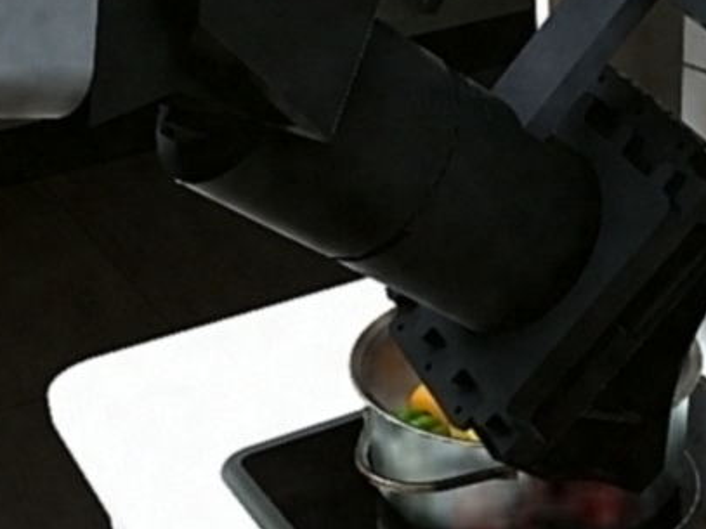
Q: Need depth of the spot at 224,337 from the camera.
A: roughly 64.1 cm
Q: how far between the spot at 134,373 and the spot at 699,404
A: roughly 24.3 cm
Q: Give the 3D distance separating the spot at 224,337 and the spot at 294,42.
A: roughly 38.7 cm
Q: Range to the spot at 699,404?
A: roughly 55.1 cm
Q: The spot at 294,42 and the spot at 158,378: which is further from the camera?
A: the spot at 158,378
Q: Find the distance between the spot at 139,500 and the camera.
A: roughly 52.5 cm
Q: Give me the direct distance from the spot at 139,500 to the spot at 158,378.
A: roughly 9.3 cm
